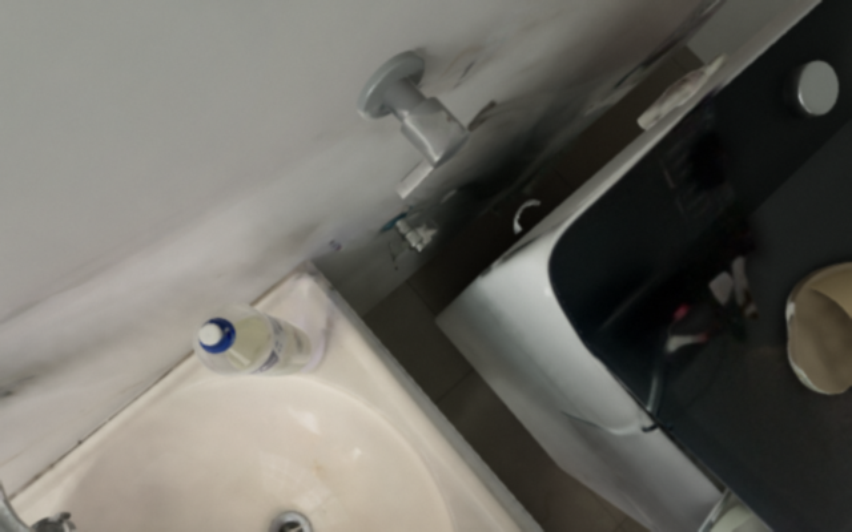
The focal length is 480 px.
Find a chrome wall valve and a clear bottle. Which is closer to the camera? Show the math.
Chrome wall valve: at (381, 96), depth ≈ 34.5 cm
Clear bottle: at (282, 354), depth ≈ 44.6 cm
Comparison: 34.5 < 44.6
Answer: chrome wall valve
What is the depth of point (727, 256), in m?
0.544
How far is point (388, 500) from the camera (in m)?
0.644
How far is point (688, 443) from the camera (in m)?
0.503
